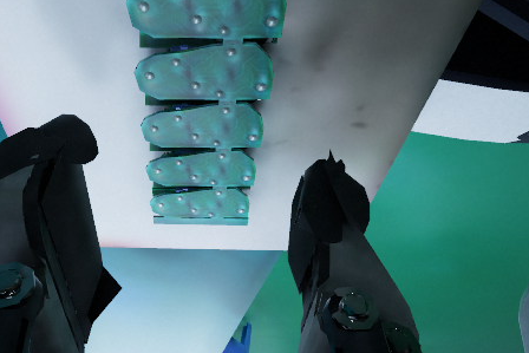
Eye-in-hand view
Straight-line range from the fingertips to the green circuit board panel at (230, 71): 3.0cm.
